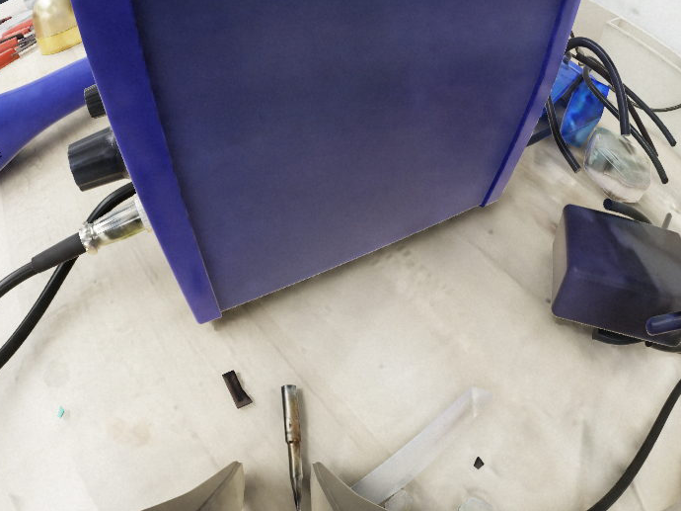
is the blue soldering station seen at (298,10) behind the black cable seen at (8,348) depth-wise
Nope
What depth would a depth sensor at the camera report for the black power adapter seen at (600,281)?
11.8 cm
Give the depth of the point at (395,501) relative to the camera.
9.9 cm
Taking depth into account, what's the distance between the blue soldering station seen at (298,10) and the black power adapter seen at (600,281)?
13.3 cm
